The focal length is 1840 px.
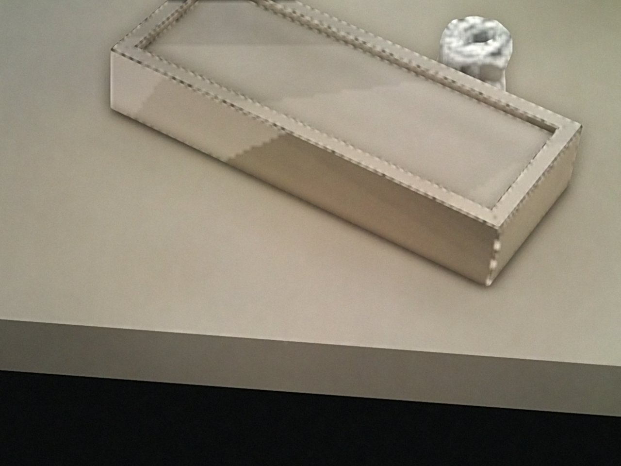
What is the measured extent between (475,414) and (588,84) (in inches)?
36.26

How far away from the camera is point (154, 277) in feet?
1.43

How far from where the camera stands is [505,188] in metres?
0.44

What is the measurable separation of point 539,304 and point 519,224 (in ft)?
0.07

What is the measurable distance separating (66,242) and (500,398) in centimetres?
11.0

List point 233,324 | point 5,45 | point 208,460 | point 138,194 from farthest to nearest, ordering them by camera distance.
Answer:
point 208,460 → point 5,45 → point 138,194 → point 233,324

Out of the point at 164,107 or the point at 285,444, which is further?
the point at 285,444

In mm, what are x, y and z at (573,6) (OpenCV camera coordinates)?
(75, -64, 524)

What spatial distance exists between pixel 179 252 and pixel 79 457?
3.039 ft

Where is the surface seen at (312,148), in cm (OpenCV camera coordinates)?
(0.1, -2.0, 44.4)

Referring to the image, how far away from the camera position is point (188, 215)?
451mm

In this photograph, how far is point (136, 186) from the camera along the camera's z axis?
45.6 centimetres

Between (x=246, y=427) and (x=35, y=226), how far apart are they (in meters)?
0.94

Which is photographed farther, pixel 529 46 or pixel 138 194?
pixel 529 46

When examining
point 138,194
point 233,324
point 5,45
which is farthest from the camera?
point 5,45

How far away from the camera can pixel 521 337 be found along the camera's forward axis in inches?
16.91

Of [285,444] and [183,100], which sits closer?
[183,100]

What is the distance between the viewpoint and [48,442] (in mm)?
1351

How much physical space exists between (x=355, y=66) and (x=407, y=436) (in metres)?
0.93

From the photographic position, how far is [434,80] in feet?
1.53

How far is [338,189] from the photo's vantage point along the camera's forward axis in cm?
44.8

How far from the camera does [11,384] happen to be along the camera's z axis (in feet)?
4.55

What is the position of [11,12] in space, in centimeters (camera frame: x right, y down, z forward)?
(-8.2, -6.0, 50.2)
